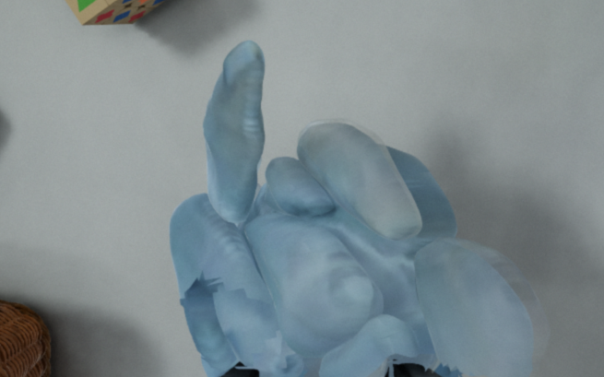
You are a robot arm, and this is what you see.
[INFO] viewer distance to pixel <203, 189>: 35.0 cm.
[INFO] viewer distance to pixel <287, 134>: 33.0 cm.
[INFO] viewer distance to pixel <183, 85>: 33.1 cm.
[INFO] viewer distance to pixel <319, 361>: 16.4 cm.
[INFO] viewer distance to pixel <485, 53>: 29.7 cm.
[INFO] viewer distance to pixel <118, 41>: 32.9 cm.
